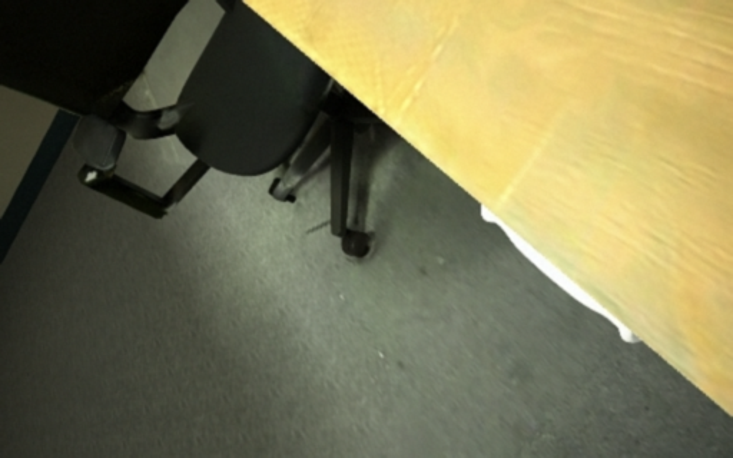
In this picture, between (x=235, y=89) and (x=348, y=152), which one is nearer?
(x=235, y=89)

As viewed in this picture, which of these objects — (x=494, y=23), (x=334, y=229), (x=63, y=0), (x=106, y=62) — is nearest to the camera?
(x=494, y=23)

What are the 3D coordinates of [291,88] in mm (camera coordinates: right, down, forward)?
(-127, -239, 1179)

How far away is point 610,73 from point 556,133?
24mm

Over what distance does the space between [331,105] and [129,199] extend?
0.511 metres

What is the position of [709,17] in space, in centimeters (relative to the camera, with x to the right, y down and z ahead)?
(9.7, -6.0, 19.7)

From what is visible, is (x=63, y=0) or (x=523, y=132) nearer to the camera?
(x=523, y=132)

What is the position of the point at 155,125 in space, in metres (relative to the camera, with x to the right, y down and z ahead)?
(-0.449, -0.221, 1.478)

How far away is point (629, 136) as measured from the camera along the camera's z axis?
0.204 meters

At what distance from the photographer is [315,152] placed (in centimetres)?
168.6

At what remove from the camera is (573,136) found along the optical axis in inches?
8.57

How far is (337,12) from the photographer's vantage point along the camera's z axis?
1.105 ft

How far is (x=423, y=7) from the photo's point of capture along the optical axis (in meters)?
0.291

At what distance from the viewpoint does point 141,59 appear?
4.606 feet

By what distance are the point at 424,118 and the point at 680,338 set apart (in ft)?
0.427

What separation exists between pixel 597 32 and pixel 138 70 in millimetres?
1330

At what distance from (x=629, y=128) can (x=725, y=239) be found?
0.046m

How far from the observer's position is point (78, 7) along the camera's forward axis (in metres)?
1.295

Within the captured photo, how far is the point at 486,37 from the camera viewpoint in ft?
0.849

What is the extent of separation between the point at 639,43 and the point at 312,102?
955 millimetres

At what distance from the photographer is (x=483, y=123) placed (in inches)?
9.70

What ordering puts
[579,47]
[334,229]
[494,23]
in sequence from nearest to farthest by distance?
[579,47] < [494,23] < [334,229]
